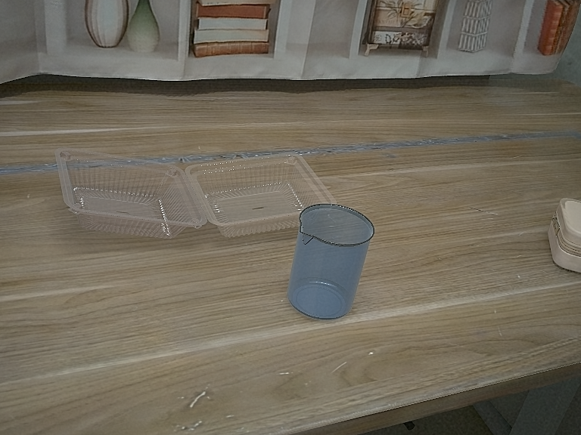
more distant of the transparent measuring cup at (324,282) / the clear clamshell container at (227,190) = The clear clamshell container
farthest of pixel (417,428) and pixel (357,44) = Pixel (417,428)
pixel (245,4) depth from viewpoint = 109.2 cm
